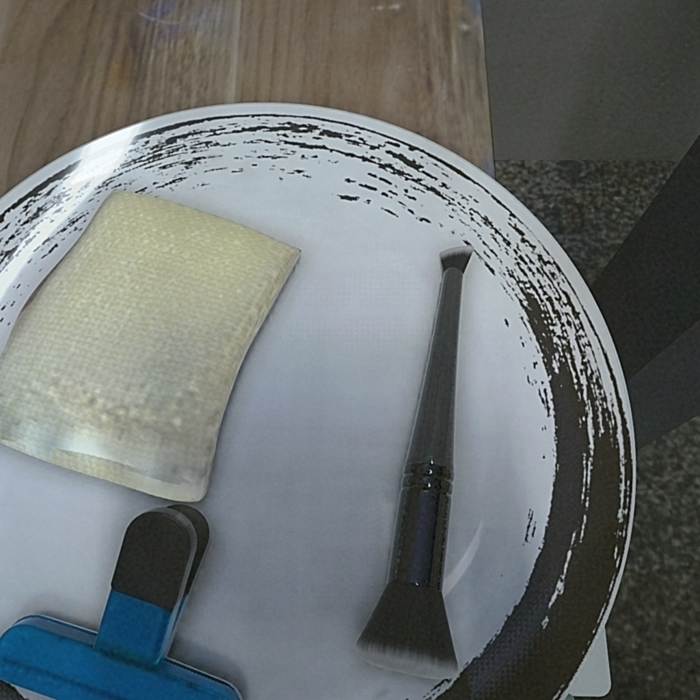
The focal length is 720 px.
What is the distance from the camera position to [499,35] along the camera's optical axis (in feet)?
3.417

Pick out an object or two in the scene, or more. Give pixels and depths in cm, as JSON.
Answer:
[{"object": "black makeup brush", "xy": [402, 616], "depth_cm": 21.1}, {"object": "pale yellow sponge", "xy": [184, 294], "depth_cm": 24.7}]

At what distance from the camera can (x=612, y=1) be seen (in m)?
0.981

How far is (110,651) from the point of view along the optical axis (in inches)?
8.50

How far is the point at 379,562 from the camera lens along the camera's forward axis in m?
0.242

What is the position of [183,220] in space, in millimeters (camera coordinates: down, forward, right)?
(-47, 262, -60)

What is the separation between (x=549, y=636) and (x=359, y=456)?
83mm

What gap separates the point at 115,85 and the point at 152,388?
154 millimetres

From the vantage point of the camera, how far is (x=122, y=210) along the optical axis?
0.263 meters

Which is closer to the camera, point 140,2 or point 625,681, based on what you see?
point 140,2

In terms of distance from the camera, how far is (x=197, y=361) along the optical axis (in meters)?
0.239

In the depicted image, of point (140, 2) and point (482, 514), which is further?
point (140, 2)

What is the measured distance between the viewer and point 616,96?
115.5cm

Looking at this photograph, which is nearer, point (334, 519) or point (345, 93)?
point (334, 519)

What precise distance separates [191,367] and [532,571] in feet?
0.427

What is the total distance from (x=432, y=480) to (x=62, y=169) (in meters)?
0.185

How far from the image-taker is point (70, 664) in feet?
0.713

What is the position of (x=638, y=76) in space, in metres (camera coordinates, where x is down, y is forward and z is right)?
(-0.421, 1.114, 0.444)
